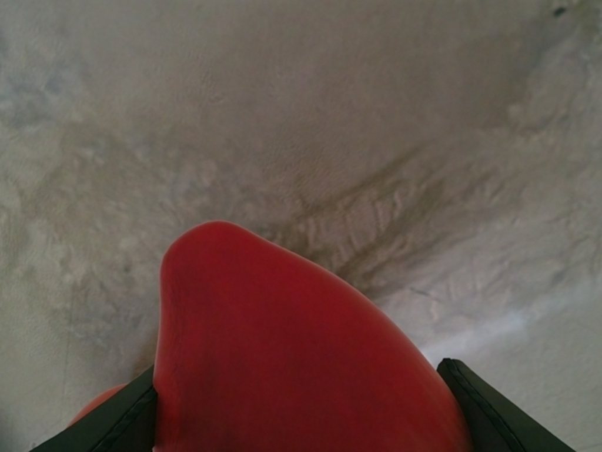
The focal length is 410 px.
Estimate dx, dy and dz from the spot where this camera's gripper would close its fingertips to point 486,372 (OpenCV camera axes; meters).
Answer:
(0.054, 0.010, 0.032)

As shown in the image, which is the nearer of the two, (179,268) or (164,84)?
(179,268)

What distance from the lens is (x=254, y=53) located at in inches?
4.25

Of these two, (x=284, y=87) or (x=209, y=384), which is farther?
(x=284, y=87)

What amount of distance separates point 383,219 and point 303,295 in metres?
0.054

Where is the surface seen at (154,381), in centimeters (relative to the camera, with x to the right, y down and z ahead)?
(-2.6, 2.8, 7.4)

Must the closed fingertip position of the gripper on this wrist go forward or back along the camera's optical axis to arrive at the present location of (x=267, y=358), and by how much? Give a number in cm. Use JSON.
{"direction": "back", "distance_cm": 2.9}

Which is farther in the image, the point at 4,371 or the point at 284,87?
the point at 4,371

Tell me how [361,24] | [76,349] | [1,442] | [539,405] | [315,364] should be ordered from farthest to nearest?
[1,442]
[76,349]
[539,405]
[361,24]
[315,364]

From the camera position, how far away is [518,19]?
0.317ft

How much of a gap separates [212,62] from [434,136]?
0.062m

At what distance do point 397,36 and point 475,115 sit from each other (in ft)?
0.092

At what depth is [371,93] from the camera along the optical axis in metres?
0.107

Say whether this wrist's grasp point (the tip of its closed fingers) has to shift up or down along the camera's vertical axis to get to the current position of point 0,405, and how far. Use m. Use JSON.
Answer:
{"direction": "down", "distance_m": 0.036}

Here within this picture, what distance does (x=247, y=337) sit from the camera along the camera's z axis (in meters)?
0.066

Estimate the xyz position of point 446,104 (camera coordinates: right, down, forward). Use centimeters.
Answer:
(3.7, -3.1, 10.5)

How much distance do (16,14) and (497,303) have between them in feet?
0.518

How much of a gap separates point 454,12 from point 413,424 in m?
0.090

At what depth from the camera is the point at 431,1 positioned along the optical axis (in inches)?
3.86

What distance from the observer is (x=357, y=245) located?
4.72 inches

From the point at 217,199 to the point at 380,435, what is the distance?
0.081 meters

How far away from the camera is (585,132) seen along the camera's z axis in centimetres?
10.2

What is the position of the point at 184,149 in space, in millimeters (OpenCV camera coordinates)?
(-33, -22, 119)

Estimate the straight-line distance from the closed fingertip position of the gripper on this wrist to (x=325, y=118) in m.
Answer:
0.066

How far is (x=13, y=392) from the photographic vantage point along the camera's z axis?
16.0cm

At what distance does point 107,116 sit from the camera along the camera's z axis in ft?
0.392

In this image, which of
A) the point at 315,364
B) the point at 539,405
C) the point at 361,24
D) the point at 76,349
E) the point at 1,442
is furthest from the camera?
the point at 1,442
